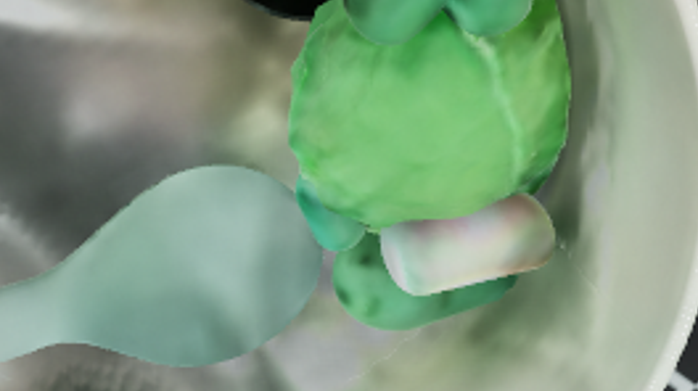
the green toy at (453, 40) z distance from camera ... 17.8 centimetres
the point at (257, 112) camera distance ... 21.2 centimetres
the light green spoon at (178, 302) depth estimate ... 21.0 centimetres
